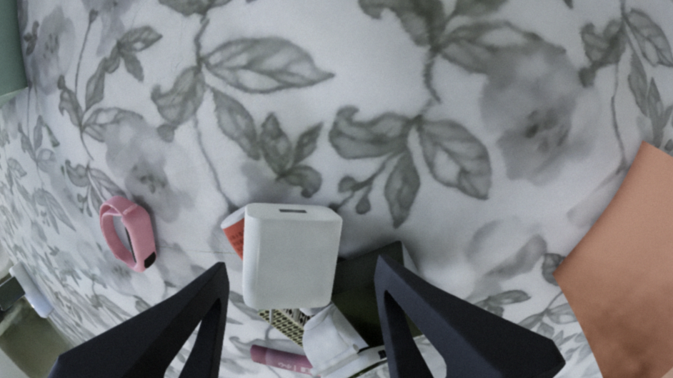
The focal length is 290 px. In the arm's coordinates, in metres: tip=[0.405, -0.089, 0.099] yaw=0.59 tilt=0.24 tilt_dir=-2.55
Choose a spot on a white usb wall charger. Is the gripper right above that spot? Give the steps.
White usb wall charger: at (279, 242)
Where the gripper would land: (304, 262)
Gap right in the image ≈ -0.010 m
Gap up in the image ≈ 0.010 m
Image right, in the arm's axes = (cos(yaw), sin(yaw)) = (cos(0.59), sin(0.59)) = (0.831, 0.556)
Image up, in the arm's axes = (-sin(yaw), cos(yaw)) = (-0.556, 0.831)
Move = gap right * image right + gap up * image up = -0.010 * (0.831, 0.556) + 0.010 * (-0.556, 0.831) = (-0.014, 0.003) m
New position = tip + move = (0.405, -0.089) + (-0.014, 0.003) = (0.391, -0.086) m
Distance to move = sqrt((-0.014)^2 + 0.003^2) = 0.014 m
Lined up (within 0.02 m)? 0.014 < 0.02, so yes
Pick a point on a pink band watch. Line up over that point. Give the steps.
Pink band watch: at (142, 240)
Where the gripper would land: (304, 262)
Gap right in the image ≈ -0.113 m
Gap up in the image ≈ -0.025 m, after correcting for the viewing angle (in raw pixels, the point is above the landing spot)
Image right, in the arm's axes = (cos(yaw), sin(yaw)) = (cos(0.59), sin(0.59)) = (0.831, 0.556)
Image up, in the arm's axes = (-sin(yaw), cos(yaw)) = (-0.556, 0.831)
Move = gap right * image right + gap up * image up = -0.113 * (0.831, 0.556) + (-0.025) * (-0.556, 0.831) = (-0.080, -0.084) m
New position = tip + move = (0.405, -0.089) + (-0.080, -0.084) = (0.325, -0.173) m
Distance to move = sqrt((-0.080)^2 + (-0.084)^2) = 0.116 m
Already lined up (within 0.02 m)? 0.116 >= 0.02, so no
